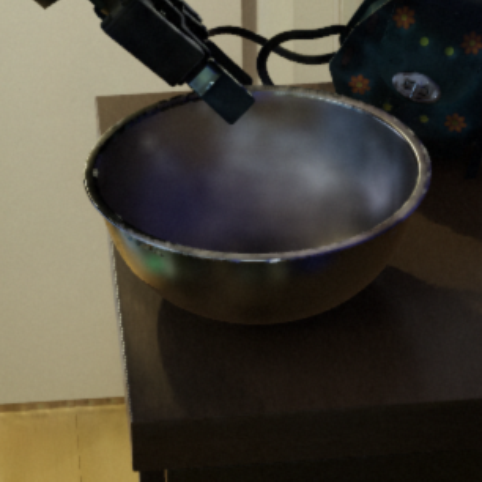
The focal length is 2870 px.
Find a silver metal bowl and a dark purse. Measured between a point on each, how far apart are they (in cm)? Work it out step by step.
Silver metal bowl: at (203, 185), depth ≈ 171.4 cm
Dark purse: at (459, 73), depth ≈ 175.2 cm
Difference in the image plane ≈ 17.0 cm
Depth difference = 175.2 - 171.4 = 3.8 cm
Distance = √(difference in the image plane² + depth difference²) = √(17.0² + 3.8²) = 17.4 cm
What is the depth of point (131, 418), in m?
1.549
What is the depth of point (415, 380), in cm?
157.3
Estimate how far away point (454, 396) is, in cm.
155.9
